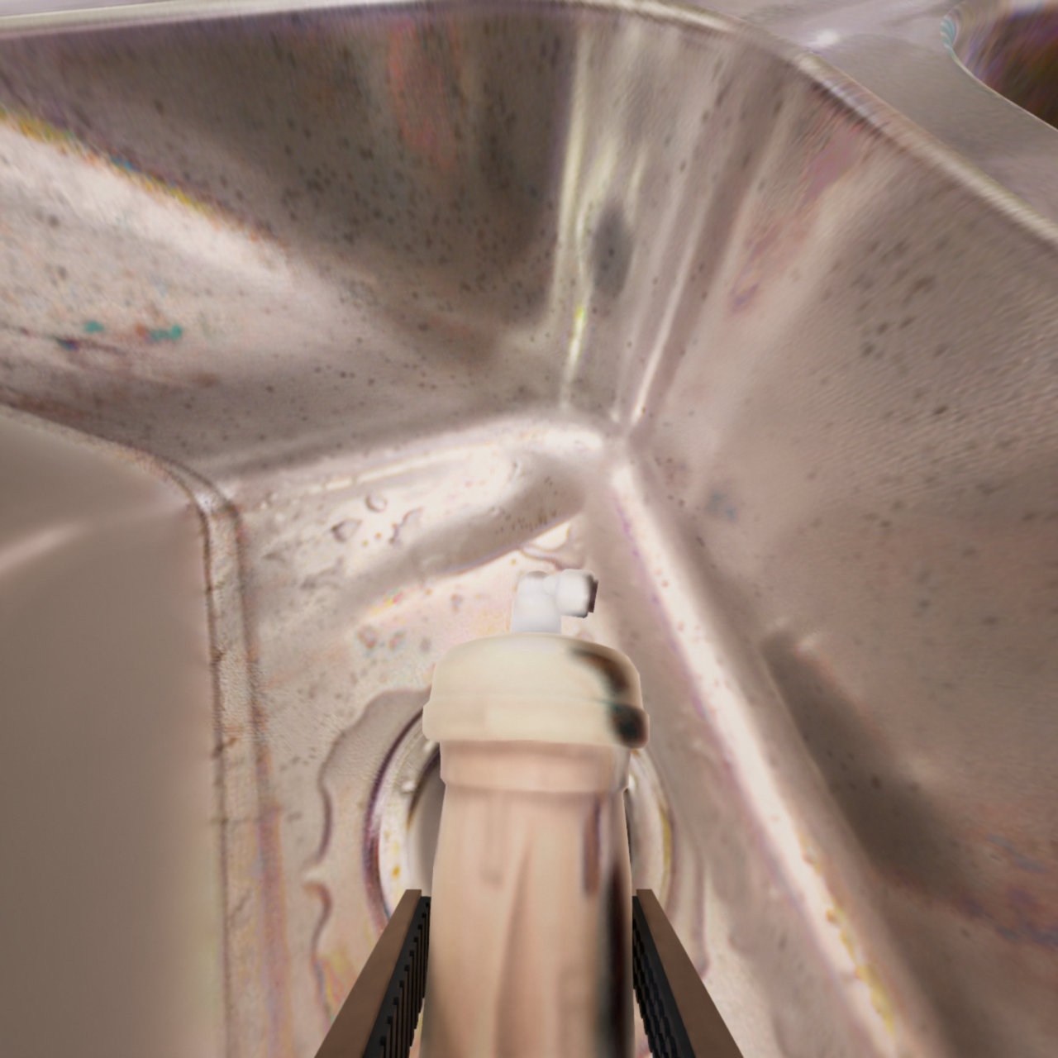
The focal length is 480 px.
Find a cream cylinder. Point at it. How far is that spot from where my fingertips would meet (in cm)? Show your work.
Where the fingertips would meet: pixel (528, 926), depth ≈ 12.8 cm
Cream cylinder: pixel (566, 722), depth ≈ 10.8 cm
Ahead = object depth - fingertip depth = 10.8 - 12.8 = -2.0 cm
Right of the fingertips ≈ 0.9 cm
Down from the fingertips ≈ -6.2 cm
Straight-line distance = √(ahead² + right² + down²) = √((-2.0)² + 0.9² + (-6.2)²) = 6.6 cm
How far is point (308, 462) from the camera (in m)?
0.235
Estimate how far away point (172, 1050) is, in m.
0.147
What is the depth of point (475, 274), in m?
0.191
